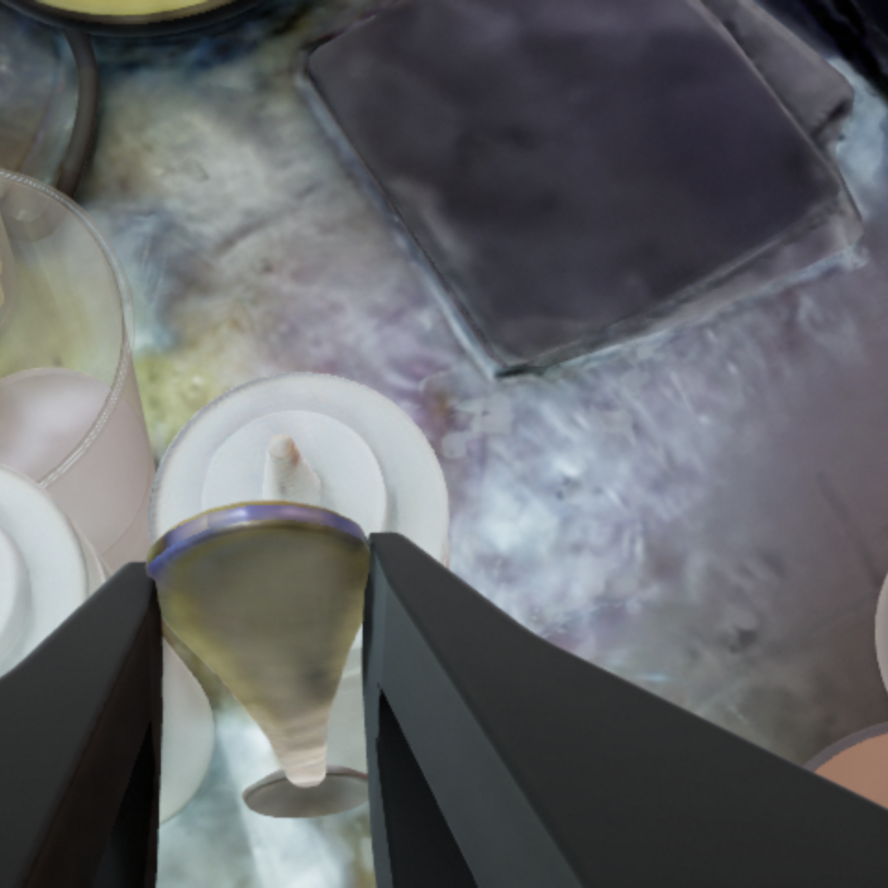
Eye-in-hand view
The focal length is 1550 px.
Is the dark curved tube at pixel (84, 137) on the left or right of the gripper as seen in the photo?
=> In this image, the dark curved tube at pixel (84, 137) sits on the gripper's left.
Is the grey folded cloth at pixel (626, 111) on the left or right of the gripper as seen in the photo?
=> In this image, the grey folded cloth at pixel (626, 111) sits on the gripper's right.
After going 190 millimeters forward, am I still short of the grey folded cloth at pixel (626, 111)?
=> yep
How far ahead of your fingertips is the dark curved tube at pixel (84, 137), counting only the way the gripper faces? I need it in mm.
=> Projected onto the approach axis, the distance from the fingertips to the dark curved tube at pixel (84, 137) comes to 429 millimeters.
